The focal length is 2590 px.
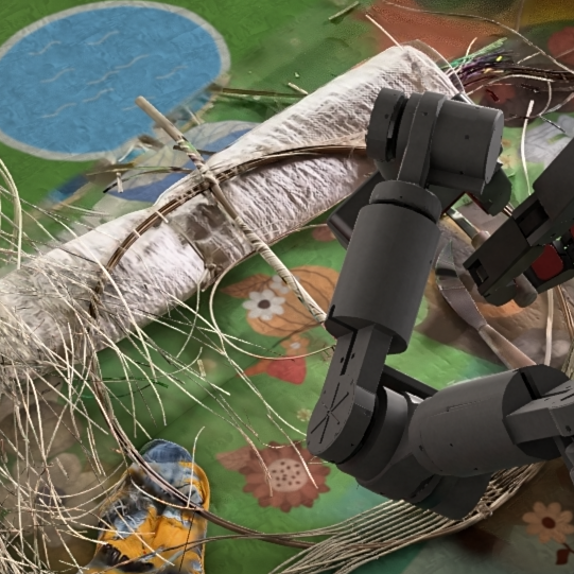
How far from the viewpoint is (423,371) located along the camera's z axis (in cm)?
287.1

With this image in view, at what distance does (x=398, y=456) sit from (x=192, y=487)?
2.174 ft

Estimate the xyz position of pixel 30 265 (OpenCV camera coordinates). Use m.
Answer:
(-0.288, -0.024, 2.907)

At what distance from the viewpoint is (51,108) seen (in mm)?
3145

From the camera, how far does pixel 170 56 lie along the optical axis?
321.3 centimetres

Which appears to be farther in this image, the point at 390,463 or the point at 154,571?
the point at 154,571

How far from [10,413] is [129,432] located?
0.134 metres

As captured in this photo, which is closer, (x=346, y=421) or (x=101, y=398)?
(x=346, y=421)

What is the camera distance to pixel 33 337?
2839 millimetres

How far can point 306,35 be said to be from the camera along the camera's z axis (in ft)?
10.648

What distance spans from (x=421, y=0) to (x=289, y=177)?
42.4cm

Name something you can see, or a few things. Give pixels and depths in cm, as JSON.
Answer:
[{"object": "knife", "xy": [510, 354], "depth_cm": 286.1}]

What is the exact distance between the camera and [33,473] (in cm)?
276.1

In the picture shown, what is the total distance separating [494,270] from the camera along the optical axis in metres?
2.629

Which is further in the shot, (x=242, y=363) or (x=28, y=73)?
(x=28, y=73)

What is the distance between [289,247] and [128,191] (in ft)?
0.682

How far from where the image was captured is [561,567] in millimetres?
2693

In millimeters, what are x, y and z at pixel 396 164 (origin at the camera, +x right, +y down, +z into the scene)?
(96, -107, 2272)
